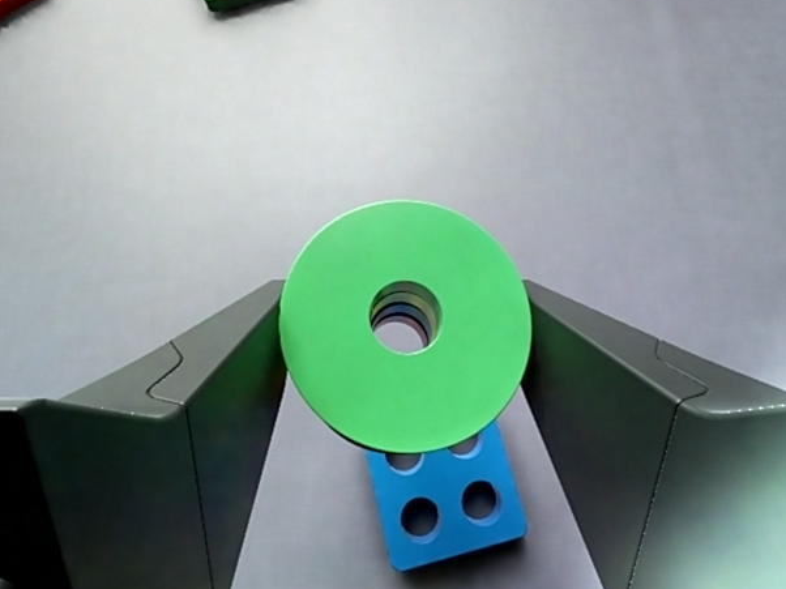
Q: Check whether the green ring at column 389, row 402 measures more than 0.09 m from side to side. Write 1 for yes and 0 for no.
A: 0
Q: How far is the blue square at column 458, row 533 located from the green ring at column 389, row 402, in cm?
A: Roughly 10.3 cm in a straight line.
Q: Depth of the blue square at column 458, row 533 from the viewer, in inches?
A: 6.4 in or so.
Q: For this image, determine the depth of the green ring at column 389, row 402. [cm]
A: 8.7 cm or so.
